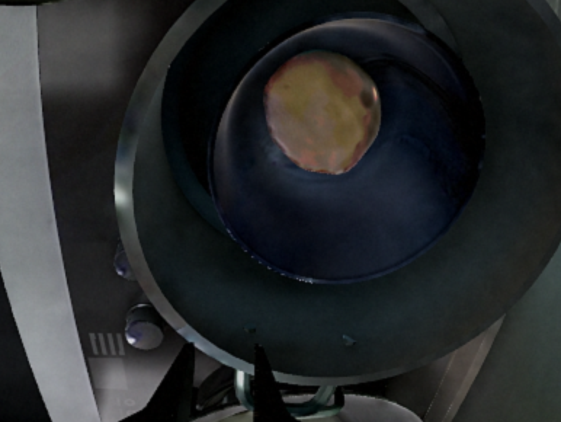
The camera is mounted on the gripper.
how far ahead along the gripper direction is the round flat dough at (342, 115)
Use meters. 0.203 meters in the pointing direction.
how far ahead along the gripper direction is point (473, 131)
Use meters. 0.160 meters in the pointing direction.
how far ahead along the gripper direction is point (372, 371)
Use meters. 0.091 meters in the pointing direction.
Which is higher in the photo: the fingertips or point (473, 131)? In the photo, point (473, 131) appears higher than the fingertips.
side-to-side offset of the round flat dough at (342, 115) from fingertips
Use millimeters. That's 66 millimeters to the right.
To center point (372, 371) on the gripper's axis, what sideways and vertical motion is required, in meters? Aligning the claw with point (372, 371) in the gripper's own frame takes 0.079 meters to the right and 0.121 meters down.
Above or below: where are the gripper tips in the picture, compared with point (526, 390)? The gripper tips appear above point (526, 390) in the picture.
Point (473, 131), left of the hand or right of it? Should be right.
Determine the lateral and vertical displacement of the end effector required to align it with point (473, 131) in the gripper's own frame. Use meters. It's 0.143 meters to the right and 0.010 meters up.
